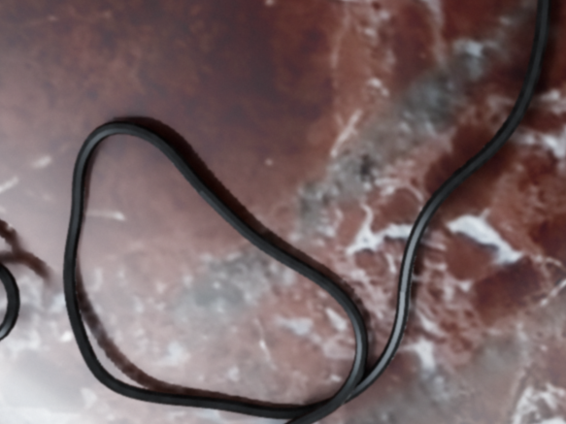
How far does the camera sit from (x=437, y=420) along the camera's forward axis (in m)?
0.185

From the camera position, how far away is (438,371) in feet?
0.597

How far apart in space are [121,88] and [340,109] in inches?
1.67

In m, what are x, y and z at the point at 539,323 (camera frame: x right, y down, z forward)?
(0.051, 0.022, 0.178)

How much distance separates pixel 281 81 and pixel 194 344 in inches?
2.25

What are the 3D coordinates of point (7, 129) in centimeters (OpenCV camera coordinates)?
(-5.4, -1.6, 17.9)

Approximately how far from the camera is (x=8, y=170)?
181 millimetres

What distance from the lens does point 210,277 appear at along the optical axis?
7.16 inches

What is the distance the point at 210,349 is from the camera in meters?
0.186

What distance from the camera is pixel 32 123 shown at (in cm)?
17.8

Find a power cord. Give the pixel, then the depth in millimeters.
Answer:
[540, 38], 162 millimeters

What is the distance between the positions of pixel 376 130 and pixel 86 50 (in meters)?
0.058

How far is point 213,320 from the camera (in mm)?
184

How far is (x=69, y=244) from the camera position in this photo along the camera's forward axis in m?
0.181

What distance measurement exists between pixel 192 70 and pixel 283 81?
0.69 inches
